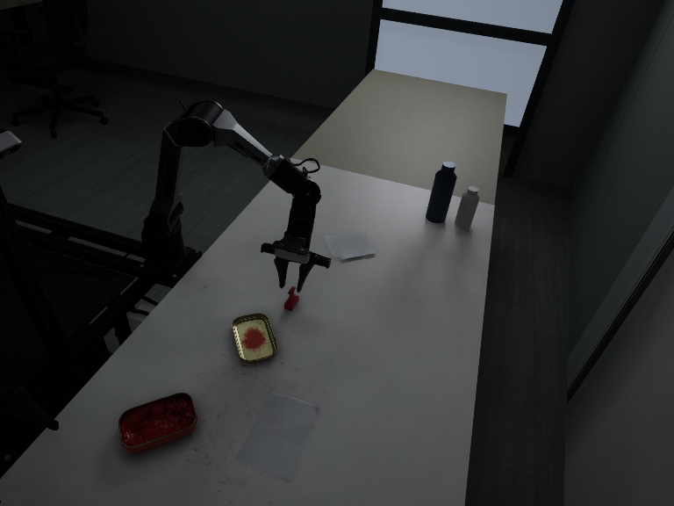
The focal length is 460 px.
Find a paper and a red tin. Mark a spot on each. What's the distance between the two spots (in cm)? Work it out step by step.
Paper: pixel (275, 439), depth ≈ 85.9 cm
Red tin: pixel (133, 422), depth ≈ 85.2 cm
Offset across the image ≈ 26.1 cm
Depth offset = 85.9 - 85.2 = 0.7 cm
Total distance = sqrt(offset across the image^2 + depth offset^2) = sqrt(26.1^2 + 0.7^2) = 26.1 cm
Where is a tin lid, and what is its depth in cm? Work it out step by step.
Position in the image: (253, 336)
Edge pixels: (235, 342), (273, 332)
Size in the image = sqrt((273 - 235)^2 + (342 - 332)^2) = 39 px
True size ≈ 8.7 cm
Depth = focal length * true size / size in the image = 460 * 8.7 / 39 = 102.6 cm
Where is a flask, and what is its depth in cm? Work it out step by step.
Position in the image: (440, 196)
Edge pixels: (434, 223), (449, 161)
Size in the image = sqrt((449 - 434)^2 + (223 - 161)^2) = 64 px
True size ≈ 19.8 cm
Depth = focal length * true size / size in the image = 460 * 19.8 / 64 = 142.3 cm
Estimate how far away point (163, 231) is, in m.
1.083
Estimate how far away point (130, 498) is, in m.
0.761
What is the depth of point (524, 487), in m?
1.588
